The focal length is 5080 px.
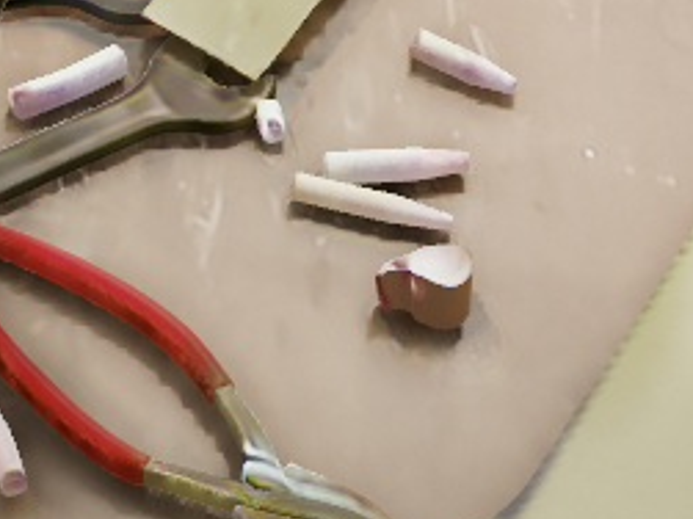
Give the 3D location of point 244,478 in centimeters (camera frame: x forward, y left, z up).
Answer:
(130.5, 2.6, -5.6)

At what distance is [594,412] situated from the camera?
52.22 inches

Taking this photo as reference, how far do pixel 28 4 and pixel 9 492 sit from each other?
0.17 m

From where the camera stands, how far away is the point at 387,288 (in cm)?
134.9

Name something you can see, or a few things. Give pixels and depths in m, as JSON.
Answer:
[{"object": "long flat strip", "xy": [688, 418], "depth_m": 1.327}]

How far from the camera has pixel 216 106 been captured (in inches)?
54.82

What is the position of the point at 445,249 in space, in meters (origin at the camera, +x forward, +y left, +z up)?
(1.353, -0.026, 0.003)

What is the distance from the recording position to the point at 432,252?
1.35 m

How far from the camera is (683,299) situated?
1.35m

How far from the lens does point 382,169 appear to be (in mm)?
1381

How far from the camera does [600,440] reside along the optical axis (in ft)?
4.33

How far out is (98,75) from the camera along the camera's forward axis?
54.97 inches

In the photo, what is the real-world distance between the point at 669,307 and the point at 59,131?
0.17 metres
